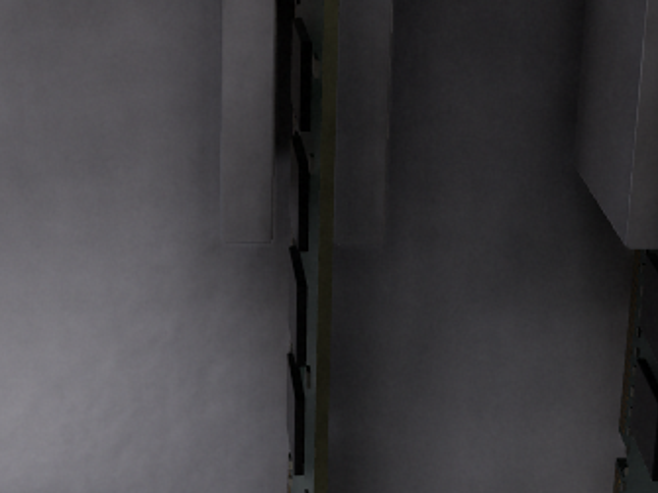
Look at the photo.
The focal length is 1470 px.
**Question:** For this image, determine the depth of the ram stick @ (x=307, y=336).
(A) 29.7 centimetres
(B) 14.2 centimetres
**Answer:** B

**Question:** What is the depth value of the spot at (x=83, y=220)?
(A) 9.5 centimetres
(B) 16.0 centimetres
**Answer:** B

**Question:** Could you estimate how far the spot at (x=44, y=488) is from the camera?
(A) 17.1 centimetres
(B) 25.0 centimetres
(C) 36.5 centimetres
**Answer:** A

**Question:** what is distance of the spot at (x=417, y=71) to the camera
(A) 15.5 centimetres
(B) 54.7 centimetres
(C) 29.1 centimetres
**Answer:** A

